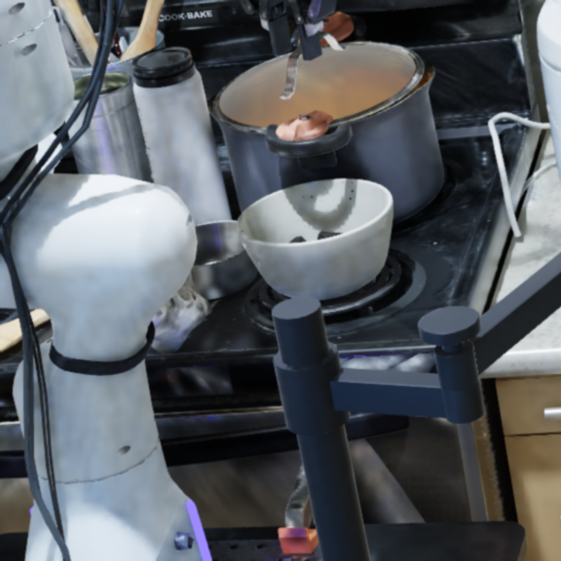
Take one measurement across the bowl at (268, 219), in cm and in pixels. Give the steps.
Real size ~ 14.5 cm
Edge pixels: (240, 239), (389, 239)
Apparent size = 389 - 240 = 149 px
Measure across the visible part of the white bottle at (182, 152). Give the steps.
Real size ~ 18.7 cm
Edge pixels: (159, 48), (198, 223)
Apparent size = sqrt((198 - 159)**2 + (223 - 48)**2) = 179 px
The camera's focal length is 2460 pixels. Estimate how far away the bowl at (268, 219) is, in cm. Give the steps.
Distance = focal length * real size / apparent size = 2460 * 14.5 / 149 = 239.4 cm
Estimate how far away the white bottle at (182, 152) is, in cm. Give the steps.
Distance = focal length * real size / apparent size = 2460 * 18.7 / 179 = 257.0 cm
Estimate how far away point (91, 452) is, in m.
2.002
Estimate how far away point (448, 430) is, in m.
2.325
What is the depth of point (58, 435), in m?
1.997
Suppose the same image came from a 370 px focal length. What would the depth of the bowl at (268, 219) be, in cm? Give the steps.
Distance = focal length * real size / apparent size = 370 * 14.5 / 149 = 36.0 cm
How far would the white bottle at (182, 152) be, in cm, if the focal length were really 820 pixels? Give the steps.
Distance = focal length * real size / apparent size = 820 * 18.7 / 179 = 85.7 cm
